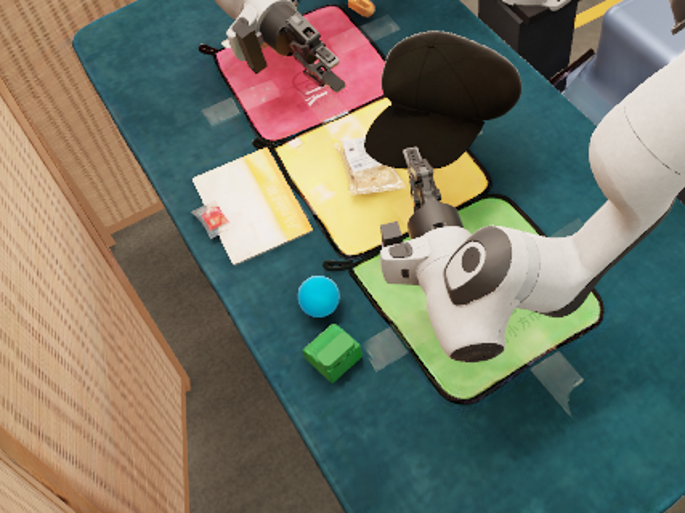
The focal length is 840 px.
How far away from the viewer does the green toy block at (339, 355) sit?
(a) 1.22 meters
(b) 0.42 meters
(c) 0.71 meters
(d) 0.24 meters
(a) 1.22 meters
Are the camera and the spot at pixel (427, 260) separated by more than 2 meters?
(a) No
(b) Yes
(a) No
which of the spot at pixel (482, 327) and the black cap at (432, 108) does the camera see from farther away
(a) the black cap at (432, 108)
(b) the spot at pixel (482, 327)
(a) the black cap at (432, 108)
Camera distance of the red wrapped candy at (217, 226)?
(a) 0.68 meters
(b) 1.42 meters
(b) 1.42 meters
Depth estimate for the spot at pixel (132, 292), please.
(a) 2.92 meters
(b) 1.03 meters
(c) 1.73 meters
(c) 1.73 meters
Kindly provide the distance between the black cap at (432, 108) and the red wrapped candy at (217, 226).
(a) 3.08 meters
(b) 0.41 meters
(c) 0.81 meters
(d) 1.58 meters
(b) 0.41 meters
